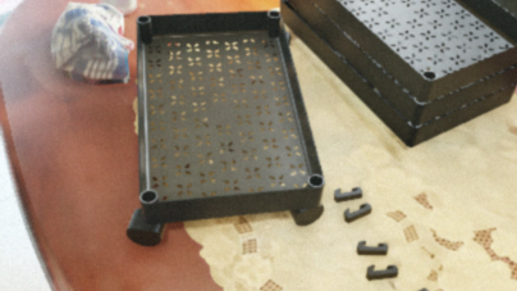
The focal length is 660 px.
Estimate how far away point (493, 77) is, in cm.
82.9
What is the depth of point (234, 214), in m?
0.693
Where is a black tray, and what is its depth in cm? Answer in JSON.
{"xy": [159, 33], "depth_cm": 88.0}
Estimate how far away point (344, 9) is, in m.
0.836
